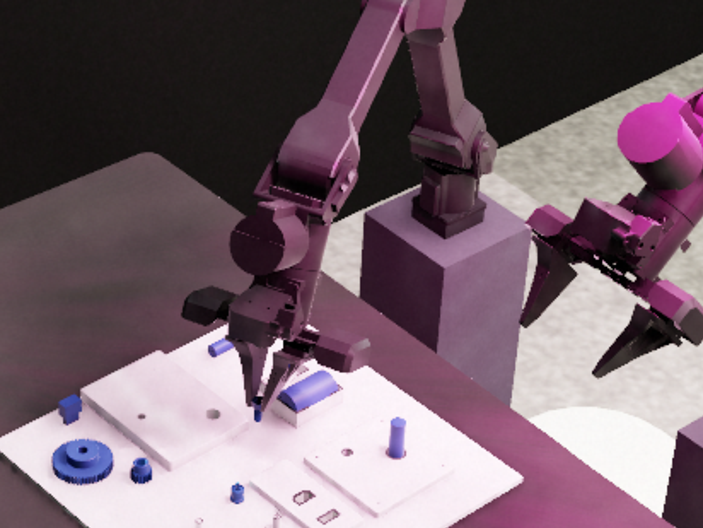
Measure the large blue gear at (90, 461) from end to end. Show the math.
Actual size ~ 6.2 cm
Opposite edges: (51, 461), (113, 461)
Apparent size = 113 - 51 = 62 px
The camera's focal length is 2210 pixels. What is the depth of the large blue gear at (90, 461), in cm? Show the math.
Distance from the camera = focal length * actual size / apparent size = 2210 * 6.2 / 62 = 221.0 cm
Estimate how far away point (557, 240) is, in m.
1.952
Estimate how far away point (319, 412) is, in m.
2.298
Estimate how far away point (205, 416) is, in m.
2.284
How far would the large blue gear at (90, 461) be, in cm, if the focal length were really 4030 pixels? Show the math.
Distance from the camera = focal length * actual size / apparent size = 4030 * 6.2 / 62 = 403.0 cm
